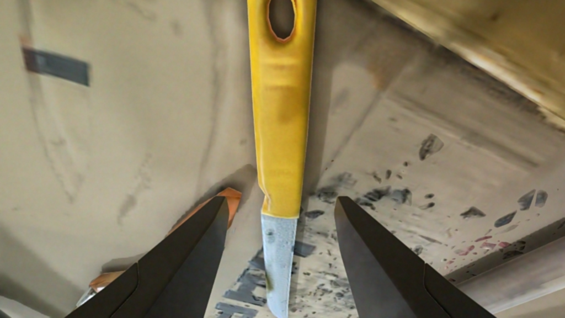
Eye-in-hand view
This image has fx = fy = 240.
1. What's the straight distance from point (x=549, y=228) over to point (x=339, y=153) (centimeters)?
15.1 cm
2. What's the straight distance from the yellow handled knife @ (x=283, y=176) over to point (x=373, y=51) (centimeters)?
6.5 cm
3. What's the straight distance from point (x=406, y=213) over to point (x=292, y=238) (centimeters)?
7.1 cm
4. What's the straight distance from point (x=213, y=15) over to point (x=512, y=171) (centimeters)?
16.5 cm
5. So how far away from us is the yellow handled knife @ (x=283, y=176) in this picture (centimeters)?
11.4 cm
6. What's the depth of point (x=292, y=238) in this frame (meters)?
0.148 m
